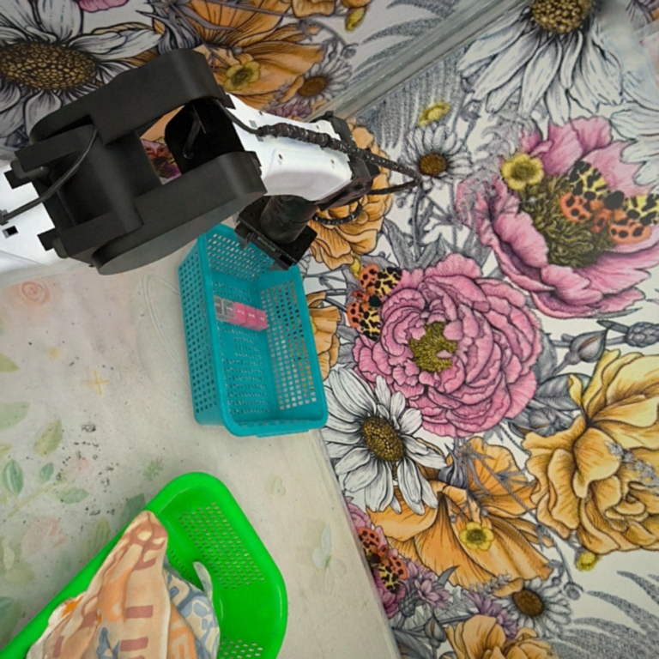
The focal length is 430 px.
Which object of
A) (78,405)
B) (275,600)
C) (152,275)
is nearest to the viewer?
(78,405)

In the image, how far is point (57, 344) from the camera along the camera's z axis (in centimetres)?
54.1

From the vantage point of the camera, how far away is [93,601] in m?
0.401

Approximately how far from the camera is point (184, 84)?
24.7 centimetres

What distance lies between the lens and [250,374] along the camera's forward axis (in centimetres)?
81.0

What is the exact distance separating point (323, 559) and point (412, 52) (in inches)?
36.46

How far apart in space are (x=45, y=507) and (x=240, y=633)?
0.302 meters

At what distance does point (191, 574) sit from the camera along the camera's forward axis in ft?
1.917

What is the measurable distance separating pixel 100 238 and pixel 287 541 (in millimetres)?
660

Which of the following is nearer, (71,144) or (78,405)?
(71,144)

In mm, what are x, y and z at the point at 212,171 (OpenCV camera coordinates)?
(-69, -93, 252)

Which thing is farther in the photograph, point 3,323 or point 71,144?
point 3,323

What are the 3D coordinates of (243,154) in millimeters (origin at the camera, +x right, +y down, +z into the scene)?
(-53, -107, 262)

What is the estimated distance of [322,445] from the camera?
3.168 ft

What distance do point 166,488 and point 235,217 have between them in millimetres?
644

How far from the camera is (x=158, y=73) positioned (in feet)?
0.807

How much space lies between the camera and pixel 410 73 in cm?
74.5
